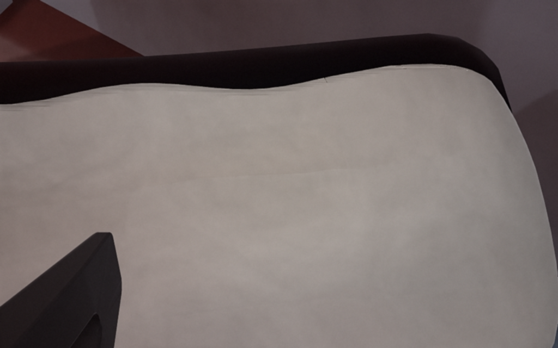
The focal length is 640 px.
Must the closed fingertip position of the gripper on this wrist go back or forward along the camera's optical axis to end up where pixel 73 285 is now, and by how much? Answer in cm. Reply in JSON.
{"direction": "back", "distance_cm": 2.4}

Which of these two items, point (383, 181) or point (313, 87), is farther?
point (313, 87)

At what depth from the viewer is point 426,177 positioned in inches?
9.32

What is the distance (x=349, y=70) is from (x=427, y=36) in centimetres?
5.4

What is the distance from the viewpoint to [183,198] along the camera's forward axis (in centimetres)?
23.2

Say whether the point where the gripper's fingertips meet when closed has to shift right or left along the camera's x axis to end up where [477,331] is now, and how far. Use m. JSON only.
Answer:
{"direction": "right", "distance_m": 0.060}

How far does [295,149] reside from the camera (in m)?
0.253

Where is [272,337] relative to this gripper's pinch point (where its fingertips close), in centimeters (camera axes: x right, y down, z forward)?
(-1.5, 4.1, 10.1)

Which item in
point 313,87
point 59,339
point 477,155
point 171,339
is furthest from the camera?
point 313,87

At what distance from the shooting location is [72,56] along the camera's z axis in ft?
2.556

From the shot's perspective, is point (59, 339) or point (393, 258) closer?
point (59, 339)

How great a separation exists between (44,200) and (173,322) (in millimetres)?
72

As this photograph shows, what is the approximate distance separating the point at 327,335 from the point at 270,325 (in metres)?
0.021

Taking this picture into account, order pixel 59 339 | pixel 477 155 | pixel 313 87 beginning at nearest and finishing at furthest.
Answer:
1. pixel 59 339
2. pixel 477 155
3. pixel 313 87

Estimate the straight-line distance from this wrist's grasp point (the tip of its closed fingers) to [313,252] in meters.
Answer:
0.107

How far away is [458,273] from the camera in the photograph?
23.3 centimetres

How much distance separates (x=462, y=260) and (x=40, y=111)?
175mm

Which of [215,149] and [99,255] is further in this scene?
[215,149]

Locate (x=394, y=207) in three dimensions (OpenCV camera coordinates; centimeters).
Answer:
(4.2, 1.2, 23.5)

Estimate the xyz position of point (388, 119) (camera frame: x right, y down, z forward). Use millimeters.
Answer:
(43, -21, 252)

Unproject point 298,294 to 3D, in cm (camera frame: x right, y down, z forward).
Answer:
(0.7, 4.1, 22.0)

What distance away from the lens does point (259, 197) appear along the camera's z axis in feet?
0.765

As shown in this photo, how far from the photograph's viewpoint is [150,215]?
9.06 inches

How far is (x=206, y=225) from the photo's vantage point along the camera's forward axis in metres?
0.224

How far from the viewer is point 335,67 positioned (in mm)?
351

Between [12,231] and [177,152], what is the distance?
0.219 feet

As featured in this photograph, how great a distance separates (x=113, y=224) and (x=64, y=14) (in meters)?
0.649
